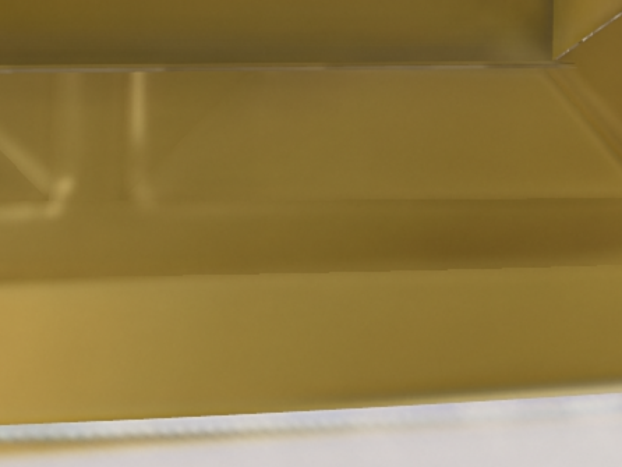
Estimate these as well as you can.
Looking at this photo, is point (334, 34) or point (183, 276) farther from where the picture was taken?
Point (183, 276)
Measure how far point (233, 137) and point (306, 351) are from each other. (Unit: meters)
0.040 m
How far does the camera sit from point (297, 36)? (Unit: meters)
0.237 m
